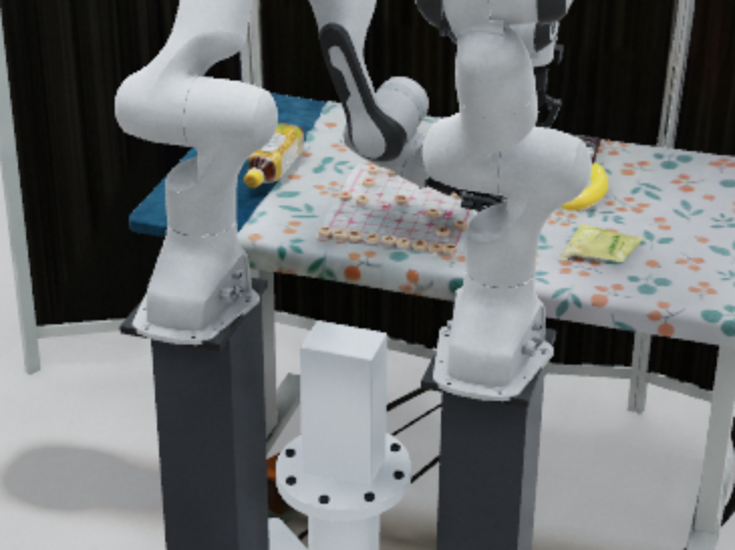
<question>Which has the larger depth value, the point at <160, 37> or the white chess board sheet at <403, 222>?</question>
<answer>I think the point at <160, 37>.</answer>
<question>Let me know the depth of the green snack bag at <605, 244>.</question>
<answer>2.67m or so.</answer>
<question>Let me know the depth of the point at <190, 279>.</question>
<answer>Approximately 2.44m.</answer>
